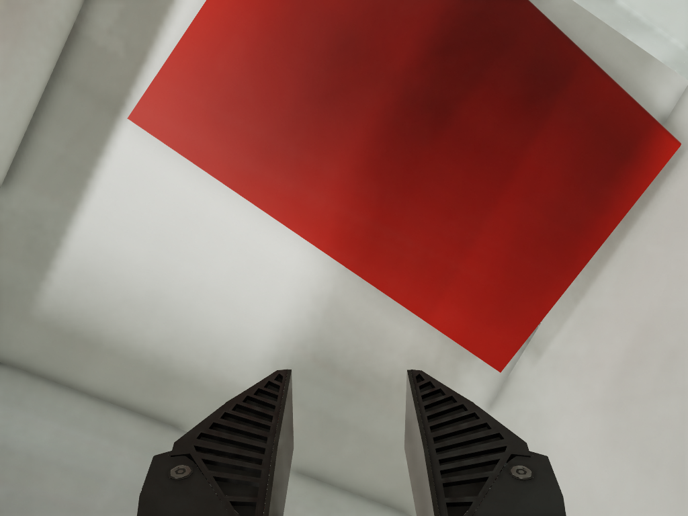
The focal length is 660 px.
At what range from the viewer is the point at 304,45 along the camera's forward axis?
328 mm

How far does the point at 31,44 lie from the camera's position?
0.286m

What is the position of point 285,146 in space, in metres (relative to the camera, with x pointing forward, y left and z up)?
(0.340, 0.030, 0.057)

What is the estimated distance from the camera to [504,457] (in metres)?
0.157

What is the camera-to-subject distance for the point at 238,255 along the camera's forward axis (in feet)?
1.281

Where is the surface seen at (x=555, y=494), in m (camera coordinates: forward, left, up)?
(0.145, -0.046, -0.052)

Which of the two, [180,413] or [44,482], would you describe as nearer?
[44,482]

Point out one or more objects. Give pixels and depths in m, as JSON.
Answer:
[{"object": "red rectangular block", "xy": [473, 202], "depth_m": 0.367}]

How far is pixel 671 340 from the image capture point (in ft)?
1.104

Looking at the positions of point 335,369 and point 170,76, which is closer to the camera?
point 170,76

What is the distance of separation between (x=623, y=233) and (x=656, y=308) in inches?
2.59

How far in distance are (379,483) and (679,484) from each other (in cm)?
20.6

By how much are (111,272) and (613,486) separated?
0.291 m

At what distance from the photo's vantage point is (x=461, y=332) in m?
0.388

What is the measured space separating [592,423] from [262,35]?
10.48 inches

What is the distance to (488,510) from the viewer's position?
14.0cm

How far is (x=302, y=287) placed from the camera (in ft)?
1.322

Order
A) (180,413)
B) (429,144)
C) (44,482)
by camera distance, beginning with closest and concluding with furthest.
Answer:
(44,482), (429,144), (180,413)
